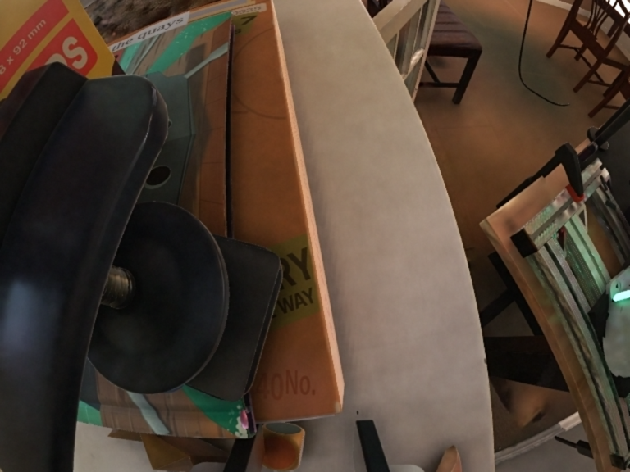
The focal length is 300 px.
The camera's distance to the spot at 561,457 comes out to 0.682 meters.
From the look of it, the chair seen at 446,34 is 1.099 meters from the camera.
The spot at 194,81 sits 0.118 meters from the camera.
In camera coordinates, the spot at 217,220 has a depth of 0.095 meters.
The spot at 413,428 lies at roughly 0.122 meters from the camera.
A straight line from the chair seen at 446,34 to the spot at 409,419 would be 1.530 meters long.
